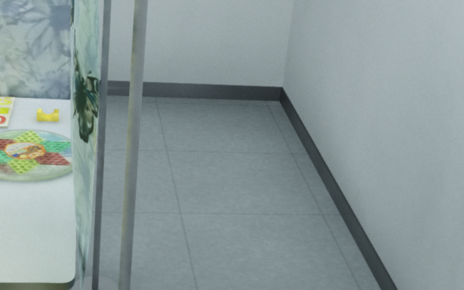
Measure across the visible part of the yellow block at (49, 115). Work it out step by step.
Real span ≈ 6.0 cm
Edge pixels: (37, 115), (58, 115)
Span in the image = 58 − 37 = 21 px
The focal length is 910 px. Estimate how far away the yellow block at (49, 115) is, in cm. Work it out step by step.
Distance = focal length × real span ÷ span in the image = 910 × 6.0 ÷ 21 = 260.0 cm
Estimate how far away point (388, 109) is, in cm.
333.7
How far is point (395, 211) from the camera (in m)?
3.245
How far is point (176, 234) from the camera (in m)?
3.560
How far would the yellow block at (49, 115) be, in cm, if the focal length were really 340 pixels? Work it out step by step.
Distance = focal length × real span ÷ span in the image = 340 × 6.0 ÷ 21 = 97.1 cm
